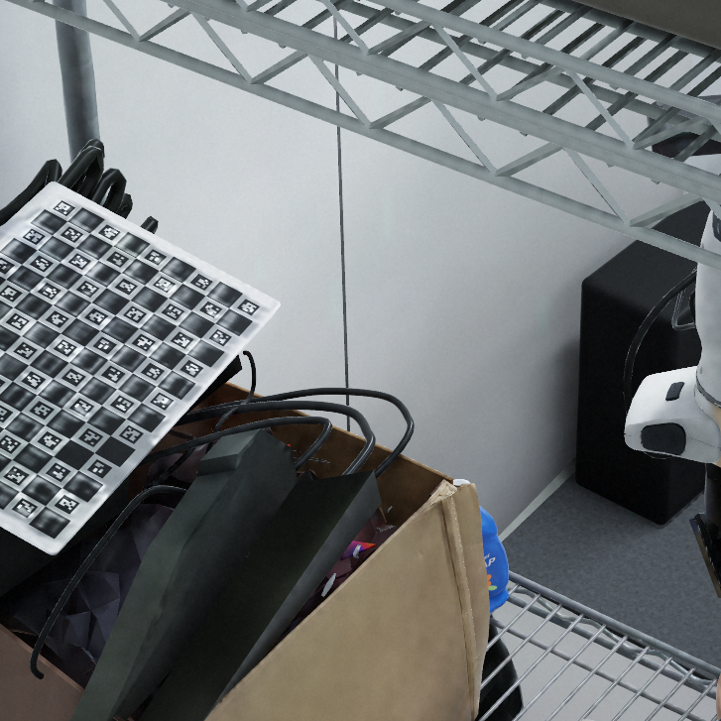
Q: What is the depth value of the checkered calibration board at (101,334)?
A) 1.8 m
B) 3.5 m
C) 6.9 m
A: A
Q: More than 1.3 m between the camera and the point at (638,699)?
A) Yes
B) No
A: A
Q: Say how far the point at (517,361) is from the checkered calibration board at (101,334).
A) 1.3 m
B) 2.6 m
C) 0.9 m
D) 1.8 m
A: A
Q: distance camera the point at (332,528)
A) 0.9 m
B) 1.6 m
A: B
